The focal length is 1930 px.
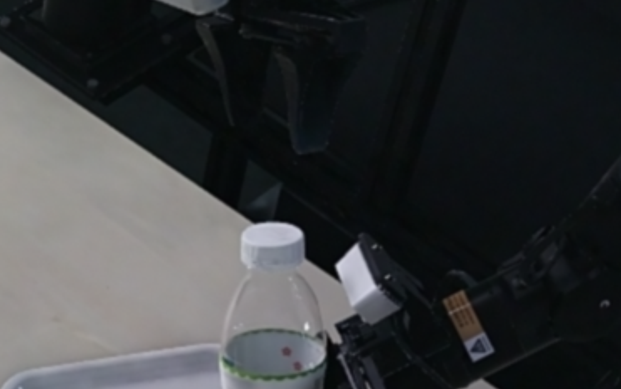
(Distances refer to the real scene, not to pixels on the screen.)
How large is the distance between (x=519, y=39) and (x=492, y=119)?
12.6cm

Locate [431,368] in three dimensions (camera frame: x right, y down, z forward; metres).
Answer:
(0.078, 0.113, 1.255)

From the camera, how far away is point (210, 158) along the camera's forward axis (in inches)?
76.69

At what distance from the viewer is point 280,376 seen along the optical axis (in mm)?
1234

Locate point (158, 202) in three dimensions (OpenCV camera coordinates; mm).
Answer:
(-125, 6, 1576)

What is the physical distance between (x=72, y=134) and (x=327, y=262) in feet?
1.361

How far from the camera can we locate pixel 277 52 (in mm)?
1178

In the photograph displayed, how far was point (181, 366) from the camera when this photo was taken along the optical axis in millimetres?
1448

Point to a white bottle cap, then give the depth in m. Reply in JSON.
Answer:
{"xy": [266, 240], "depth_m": 1.223}

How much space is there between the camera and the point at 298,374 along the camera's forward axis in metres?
1.237

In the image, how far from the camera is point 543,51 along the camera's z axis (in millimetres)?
1833

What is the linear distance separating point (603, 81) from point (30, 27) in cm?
54.0

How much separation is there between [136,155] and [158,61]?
0.354 feet

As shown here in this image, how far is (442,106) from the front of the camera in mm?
1748

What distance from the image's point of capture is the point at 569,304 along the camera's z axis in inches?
48.91
